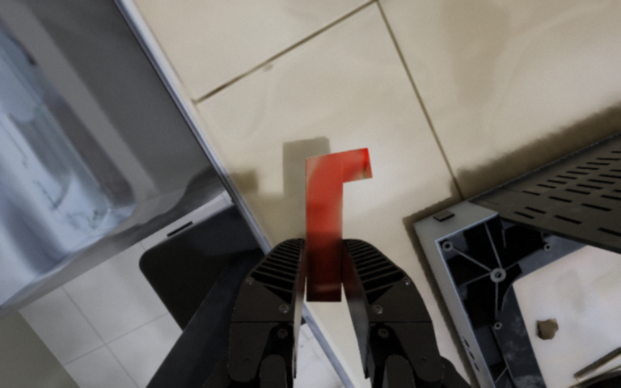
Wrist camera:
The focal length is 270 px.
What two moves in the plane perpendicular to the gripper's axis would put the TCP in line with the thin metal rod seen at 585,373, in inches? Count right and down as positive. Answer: (10.0, 6.5)
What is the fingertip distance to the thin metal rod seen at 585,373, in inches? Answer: 12.1
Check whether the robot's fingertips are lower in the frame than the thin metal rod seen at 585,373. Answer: no
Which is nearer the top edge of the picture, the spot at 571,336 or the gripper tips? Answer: the gripper tips
